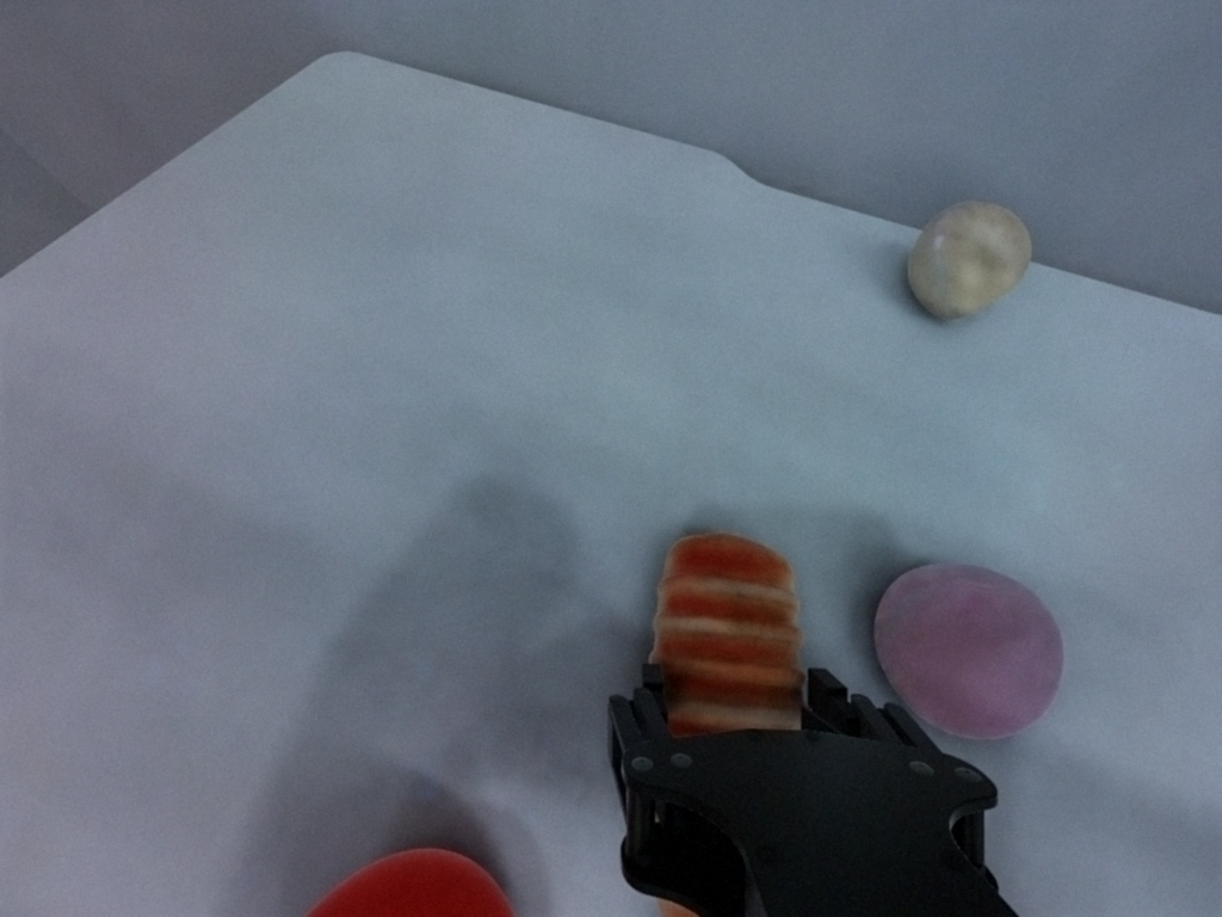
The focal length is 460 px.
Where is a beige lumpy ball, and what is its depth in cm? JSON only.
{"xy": [992, 248], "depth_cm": 26.4}
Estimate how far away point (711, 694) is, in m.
0.17
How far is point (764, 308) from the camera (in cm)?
30.8
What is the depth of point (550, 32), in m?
0.36
